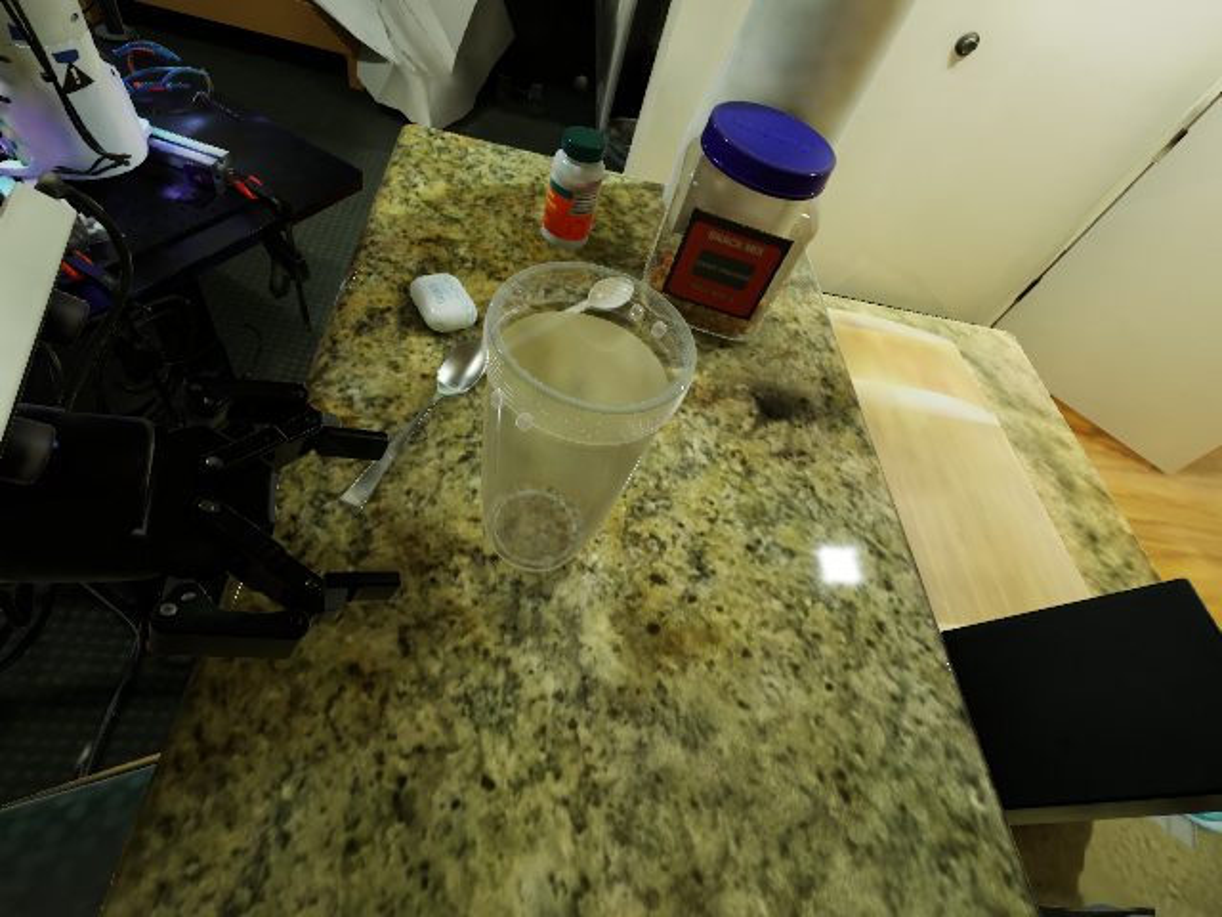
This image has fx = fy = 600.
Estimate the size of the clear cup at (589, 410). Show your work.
Physical span ≈ 15.7 cm
Endpoints: (589, 263), (589, 540)
Span in the image = 540 - 263 = 277 px
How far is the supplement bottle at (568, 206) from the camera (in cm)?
58.6
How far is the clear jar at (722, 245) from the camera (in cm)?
54.3
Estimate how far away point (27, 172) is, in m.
0.715
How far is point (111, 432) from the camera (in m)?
0.255
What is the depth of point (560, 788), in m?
0.334
